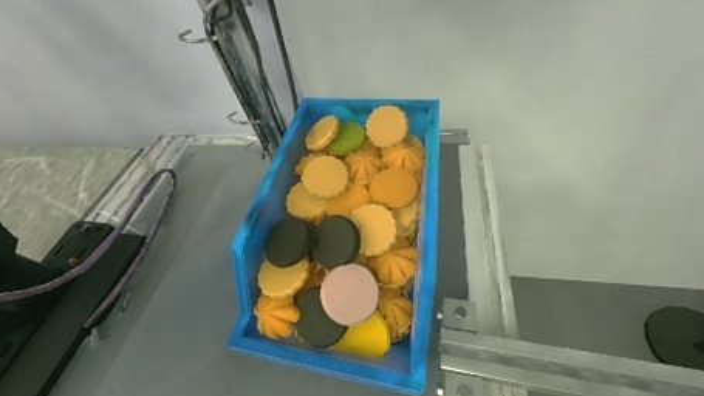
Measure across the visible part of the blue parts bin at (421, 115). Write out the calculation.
True size ≈ 25.8 cm
Edges: (329, 374), (338, 99)
Size in the image = √((338 − 329)² + (374 − 99)²) = 275 px
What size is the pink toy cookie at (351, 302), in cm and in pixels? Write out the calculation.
True size ≈ 4.3 cm
Edges: (344, 266), (356, 324)
Size in the image = √((356 − 344)² + (324 − 266)²) = 59 px
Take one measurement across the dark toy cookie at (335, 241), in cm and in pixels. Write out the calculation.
True size ≈ 4.2 cm
Edges: (335, 215), (335, 267)
Size in the image = 267 − 215 = 52 px
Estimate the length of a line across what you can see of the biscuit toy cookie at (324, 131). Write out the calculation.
True size ≈ 4.4 cm
Edges: (308, 148), (337, 119)
Size in the image = √((337 − 308)² + (148 − 119)²) = 41 px
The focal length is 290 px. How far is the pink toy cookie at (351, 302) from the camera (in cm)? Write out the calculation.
Depth = focal length × true size / size in the image = 290 × 4.3 / 59 = 21.1 cm
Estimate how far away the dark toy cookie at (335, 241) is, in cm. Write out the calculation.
Depth = focal length × true size / size in the image = 290 × 4.2 / 52 = 23.4 cm
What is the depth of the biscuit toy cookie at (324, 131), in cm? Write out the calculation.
Depth = focal length × true size / size in the image = 290 × 4.4 / 41 = 31.1 cm
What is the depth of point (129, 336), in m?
0.309
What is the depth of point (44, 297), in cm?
32.6
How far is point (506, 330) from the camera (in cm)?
26.8
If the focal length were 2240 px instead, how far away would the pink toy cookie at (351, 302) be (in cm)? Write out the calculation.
Depth = focal length × true size / size in the image = 2240 × 4.3 / 59 = 163.3 cm
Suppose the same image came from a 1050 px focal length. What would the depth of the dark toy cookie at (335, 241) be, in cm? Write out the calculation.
Depth = focal length × true size / size in the image = 1050 × 4.2 / 52 = 84.8 cm
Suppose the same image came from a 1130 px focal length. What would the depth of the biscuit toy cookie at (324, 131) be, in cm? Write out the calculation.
Depth = focal length × true size / size in the image = 1130 × 4.4 / 41 = 121.3 cm
